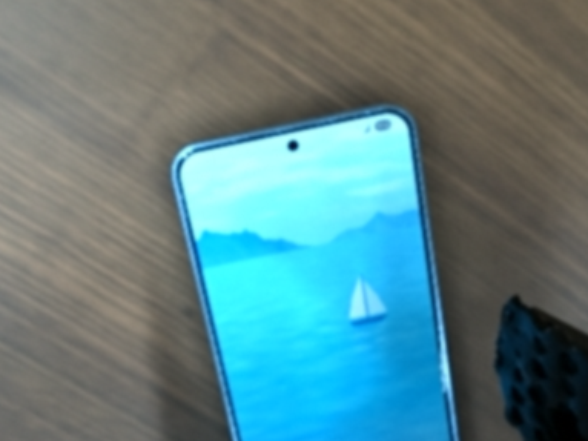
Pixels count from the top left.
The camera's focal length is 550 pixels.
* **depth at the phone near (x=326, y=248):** 0.166 metres
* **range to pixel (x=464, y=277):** 0.187 metres
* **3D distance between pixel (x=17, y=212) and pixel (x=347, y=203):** 0.097 metres
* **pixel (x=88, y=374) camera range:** 0.174 metres
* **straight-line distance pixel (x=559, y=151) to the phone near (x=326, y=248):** 0.080 metres
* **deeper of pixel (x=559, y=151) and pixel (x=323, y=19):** pixel (x=559, y=151)
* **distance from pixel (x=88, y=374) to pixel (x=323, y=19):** 0.131 metres
